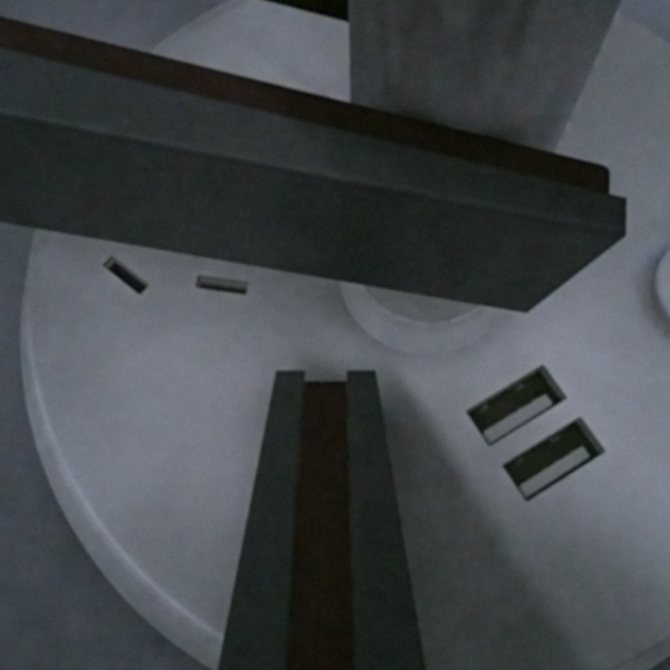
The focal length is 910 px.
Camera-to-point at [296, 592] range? About 0.077m
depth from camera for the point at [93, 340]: About 0.125m
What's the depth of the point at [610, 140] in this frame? About 0.136m
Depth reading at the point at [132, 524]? About 0.117m
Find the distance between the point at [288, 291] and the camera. About 0.128m
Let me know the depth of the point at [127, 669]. About 0.139m
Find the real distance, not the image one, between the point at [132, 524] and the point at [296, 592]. About 0.046m
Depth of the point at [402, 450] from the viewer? About 0.120m
